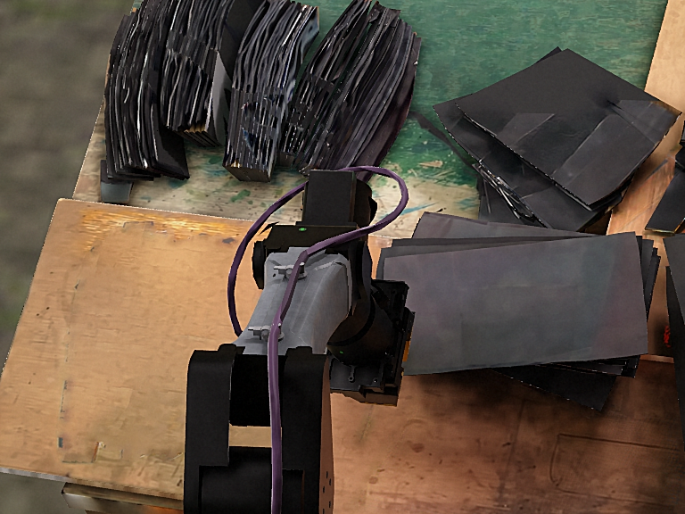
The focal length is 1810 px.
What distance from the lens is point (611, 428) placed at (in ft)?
5.387

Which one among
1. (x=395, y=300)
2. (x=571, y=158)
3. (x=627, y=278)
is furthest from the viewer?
(x=571, y=158)

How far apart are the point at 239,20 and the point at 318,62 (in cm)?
12.4

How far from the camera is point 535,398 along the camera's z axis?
1.668 meters

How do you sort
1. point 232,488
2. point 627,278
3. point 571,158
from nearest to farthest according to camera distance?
point 232,488, point 627,278, point 571,158

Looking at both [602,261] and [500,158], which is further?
[500,158]

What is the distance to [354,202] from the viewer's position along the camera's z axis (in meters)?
1.478

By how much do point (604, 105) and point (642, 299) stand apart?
24.6 centimetres

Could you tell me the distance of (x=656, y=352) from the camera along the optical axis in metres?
1.668

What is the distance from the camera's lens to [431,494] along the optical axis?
1.626 m

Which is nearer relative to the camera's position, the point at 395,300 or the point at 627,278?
the point at 395,300

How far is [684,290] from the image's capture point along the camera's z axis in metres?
1.611

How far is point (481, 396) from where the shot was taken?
5.497 feet

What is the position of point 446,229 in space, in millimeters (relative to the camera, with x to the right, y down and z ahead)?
(99, -26, 1734)

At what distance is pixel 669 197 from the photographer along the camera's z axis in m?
1.749

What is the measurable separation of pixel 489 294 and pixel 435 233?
0.096 meters

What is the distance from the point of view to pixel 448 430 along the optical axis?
1.660 m

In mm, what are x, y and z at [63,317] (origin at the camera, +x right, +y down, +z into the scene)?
(-273, 59, 1778)

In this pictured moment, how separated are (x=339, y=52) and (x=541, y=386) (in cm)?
44.2

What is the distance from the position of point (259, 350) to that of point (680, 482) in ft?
1.804

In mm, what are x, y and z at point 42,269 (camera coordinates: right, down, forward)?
(-300, 12, 1813)

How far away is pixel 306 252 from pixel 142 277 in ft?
1.644

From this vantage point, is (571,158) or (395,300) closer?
(395,300)
